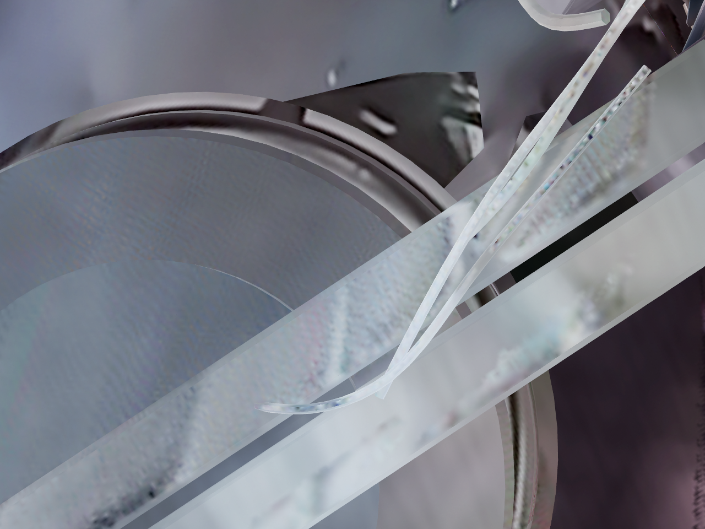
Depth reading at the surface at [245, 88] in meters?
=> Around 1.124 m.
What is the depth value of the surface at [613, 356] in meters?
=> That's 1.114 m.
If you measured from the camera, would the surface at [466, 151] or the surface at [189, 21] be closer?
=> The surface at [466, 151] is in front.
